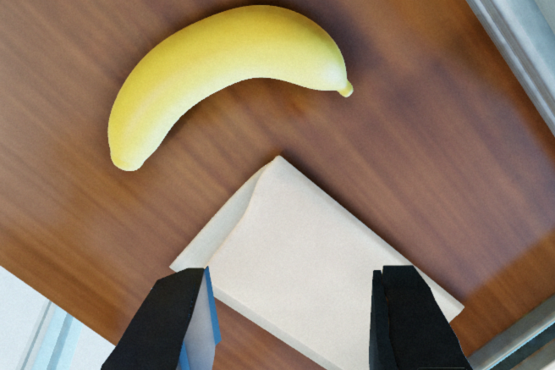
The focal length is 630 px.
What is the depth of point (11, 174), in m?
0.234
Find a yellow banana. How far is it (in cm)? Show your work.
Location: (191, 61)
Edge pixels: (110, 114), (331, 37)
Span in the image = √((331 − 110)² + (114 − 37)²) = 234 px
Actual span ≈ 7.7 cm
Distance = focal length × actual span / span in the image = 630 × 7.7 / 234 = 20.7 cm
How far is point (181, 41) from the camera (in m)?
0.198
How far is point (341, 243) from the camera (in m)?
0.263
